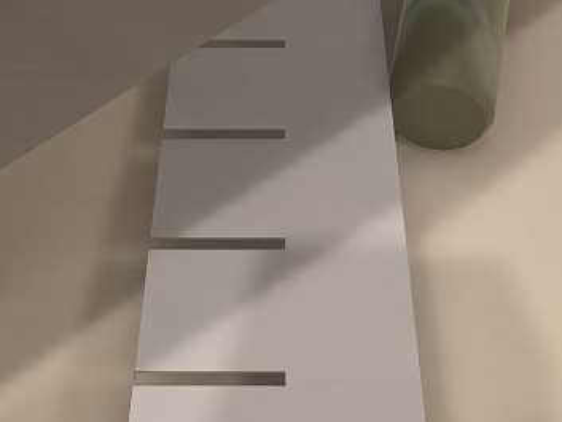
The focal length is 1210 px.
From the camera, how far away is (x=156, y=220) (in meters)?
0.141

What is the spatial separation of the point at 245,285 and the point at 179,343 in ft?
0.035

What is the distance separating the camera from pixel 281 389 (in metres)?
0.122

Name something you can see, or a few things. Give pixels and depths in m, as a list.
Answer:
- white slotted strip (317,185): 0.145 m

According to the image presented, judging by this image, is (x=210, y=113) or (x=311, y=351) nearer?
(x=311, y=351)

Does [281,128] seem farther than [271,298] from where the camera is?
Yes

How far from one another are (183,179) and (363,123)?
0.025m

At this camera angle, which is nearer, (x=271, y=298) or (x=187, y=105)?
(x=271, y=298)

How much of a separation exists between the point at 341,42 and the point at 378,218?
0.036 metres

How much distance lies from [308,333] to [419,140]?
0.045 metres

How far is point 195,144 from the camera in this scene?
15.1 centimetres

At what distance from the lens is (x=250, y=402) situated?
4.77 inches

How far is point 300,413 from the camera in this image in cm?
12.0

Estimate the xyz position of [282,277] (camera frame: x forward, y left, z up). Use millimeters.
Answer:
(134, 0, -7)

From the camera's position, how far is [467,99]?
156 mm

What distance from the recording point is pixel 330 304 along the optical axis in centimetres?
13.1

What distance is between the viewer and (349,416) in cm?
12.0

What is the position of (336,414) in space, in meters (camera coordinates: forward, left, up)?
(0.120, -0.005, -0.020)
